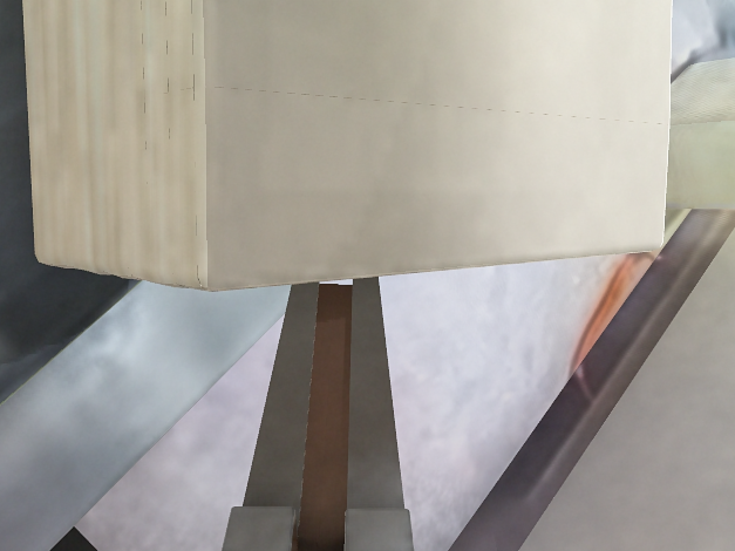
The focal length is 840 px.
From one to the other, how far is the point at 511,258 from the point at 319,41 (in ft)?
0.120

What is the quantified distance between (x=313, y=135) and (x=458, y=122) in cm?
2.0

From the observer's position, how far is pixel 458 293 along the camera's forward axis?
139.5 centimetres

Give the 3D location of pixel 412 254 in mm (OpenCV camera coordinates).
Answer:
(5, -2, 91)

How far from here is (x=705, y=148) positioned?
61.25 inches

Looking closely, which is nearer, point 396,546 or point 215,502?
point 396,546

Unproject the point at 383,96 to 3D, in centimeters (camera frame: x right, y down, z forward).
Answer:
(0.2, -1.8, 8.6)

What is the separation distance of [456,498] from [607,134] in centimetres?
137.3

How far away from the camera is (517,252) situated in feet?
0.334

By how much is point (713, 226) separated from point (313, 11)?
6.042 feet

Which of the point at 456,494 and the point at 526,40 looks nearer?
the point at 526,40

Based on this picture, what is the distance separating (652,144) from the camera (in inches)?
4.66

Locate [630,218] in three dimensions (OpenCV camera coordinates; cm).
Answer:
(3.6, -0.8, 11.7)

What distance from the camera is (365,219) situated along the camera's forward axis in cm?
8.6

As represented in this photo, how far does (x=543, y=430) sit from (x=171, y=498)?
72.7 centimetres

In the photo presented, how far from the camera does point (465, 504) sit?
1437 mm

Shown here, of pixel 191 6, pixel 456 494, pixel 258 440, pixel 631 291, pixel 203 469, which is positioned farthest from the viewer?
pixel 631 291

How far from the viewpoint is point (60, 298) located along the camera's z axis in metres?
0.152

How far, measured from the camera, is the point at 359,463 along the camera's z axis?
9.2 centimetres

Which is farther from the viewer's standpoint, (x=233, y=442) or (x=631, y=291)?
(x=631, y=291)

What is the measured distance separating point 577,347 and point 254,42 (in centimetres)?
160.5

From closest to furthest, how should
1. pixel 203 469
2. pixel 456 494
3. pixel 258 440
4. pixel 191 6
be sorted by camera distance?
pixel 191 6
pixel 258 440
pixel 203 469
pixel 456 494

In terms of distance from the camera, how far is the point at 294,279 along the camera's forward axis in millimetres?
81
